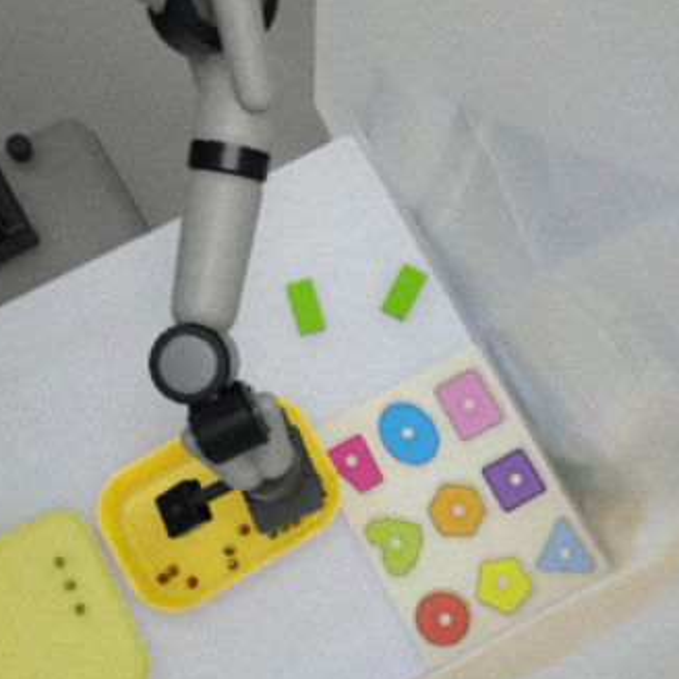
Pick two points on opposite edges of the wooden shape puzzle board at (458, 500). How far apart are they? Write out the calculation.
Actual size ~ 21.5 cm
Endpoints: (366, 552), (542, 455)
Size in pixels = sqrt((542 - 366)**2 + (552 - 455)**2) = 201 px
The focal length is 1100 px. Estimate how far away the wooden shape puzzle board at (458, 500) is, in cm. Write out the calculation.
Depth = focal length * actual size / size in pixels = 1100 * 21.5 / 201 = 117.7 cm
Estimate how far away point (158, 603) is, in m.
1.09
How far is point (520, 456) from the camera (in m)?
1.17
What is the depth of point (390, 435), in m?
1.17
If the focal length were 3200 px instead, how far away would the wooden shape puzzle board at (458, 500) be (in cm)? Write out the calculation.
Depth = focal length * actual size / size in pixels = 3200 * 21.5 / 201 = 342.3 cm
